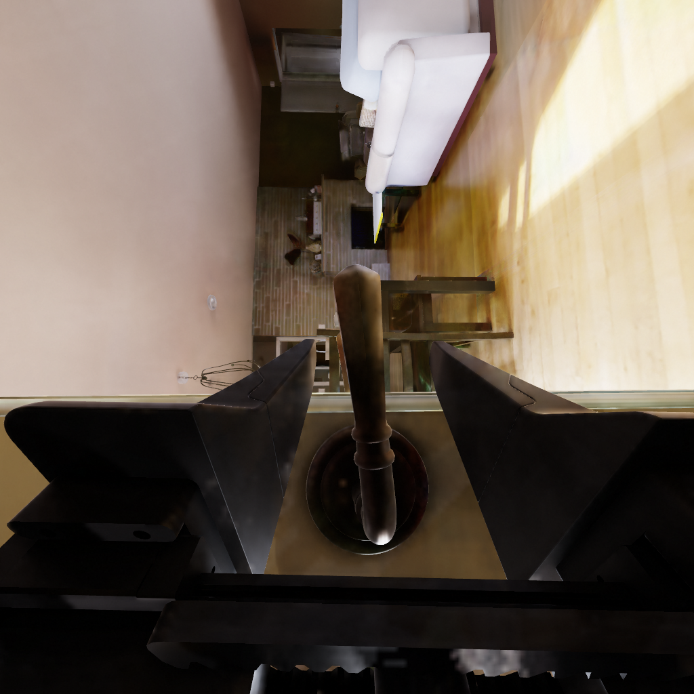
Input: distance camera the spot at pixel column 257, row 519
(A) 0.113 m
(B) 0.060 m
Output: B
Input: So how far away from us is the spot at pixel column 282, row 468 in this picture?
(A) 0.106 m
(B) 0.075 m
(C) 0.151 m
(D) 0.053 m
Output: B
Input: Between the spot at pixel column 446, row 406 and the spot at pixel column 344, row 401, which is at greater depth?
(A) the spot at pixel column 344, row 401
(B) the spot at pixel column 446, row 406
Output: A
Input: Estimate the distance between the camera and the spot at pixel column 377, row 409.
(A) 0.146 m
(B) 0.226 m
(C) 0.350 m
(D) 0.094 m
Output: D
